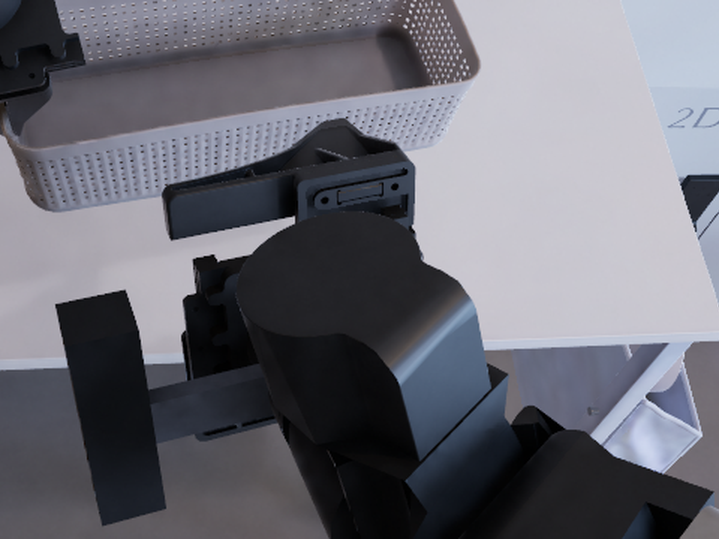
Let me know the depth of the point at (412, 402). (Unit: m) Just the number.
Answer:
0.307
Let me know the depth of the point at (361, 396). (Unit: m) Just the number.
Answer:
0.320
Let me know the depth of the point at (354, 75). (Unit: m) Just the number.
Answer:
0.631
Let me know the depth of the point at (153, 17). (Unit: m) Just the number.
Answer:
0.585
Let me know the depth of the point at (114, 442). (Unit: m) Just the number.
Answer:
0.400
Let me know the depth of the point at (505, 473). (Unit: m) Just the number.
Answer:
0.363
